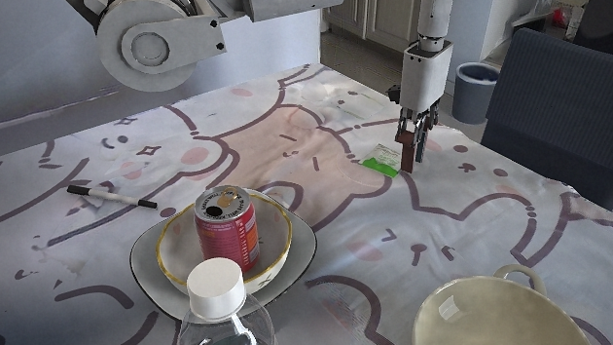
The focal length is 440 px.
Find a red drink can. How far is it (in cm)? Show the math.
Position in the image: (229, 205)
Edge pixels: (196, 233), (256, 226)
Size in pixels = √((256 − 196)² + (233 − 226)²) = 60 px
Physical size ≈ 6.3 cm
Depth = focal length × physical size ÷ size in pixels = 440 × 6.3 ÷ 60 = 46.2 cm
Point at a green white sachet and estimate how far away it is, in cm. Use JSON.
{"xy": [376, 161], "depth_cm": 72.7}
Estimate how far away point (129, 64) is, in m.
0.304
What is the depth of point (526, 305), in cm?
47.5
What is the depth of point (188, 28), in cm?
30.9
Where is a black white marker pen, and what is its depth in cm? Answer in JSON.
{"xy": [118, 198], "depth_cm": 61.5}
